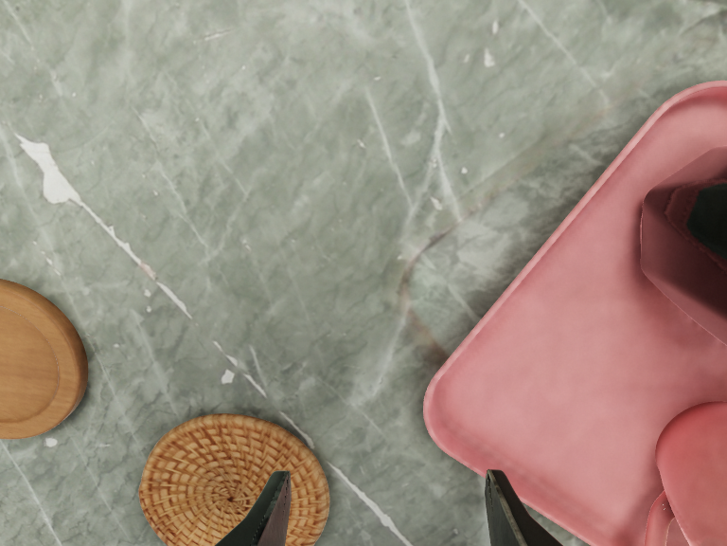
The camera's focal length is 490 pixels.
1. Report the depth value at point <531, 459>.
0.273 metres.
2. Work out how far point <122, 260> is from the camera's viewpoint.
0.256 metres.
3. What distance is point <9, 87> from the camera at?
0.235 metres.
4. Next, the distance between point <73, 123> and point <531, 459>.
0.291 metres.
5. How far away from the viewer does point <448, 202> sit?
0.237 metres.
6. How far is it from point <344, 409> over to point <448, 202>?
0.127 metres.
7. Range to point <115, 125>?
0.237 metres.
8. Which of these is closer to the viewer: point <73, 123> or point <344, 409>?
Point <73, 123>.
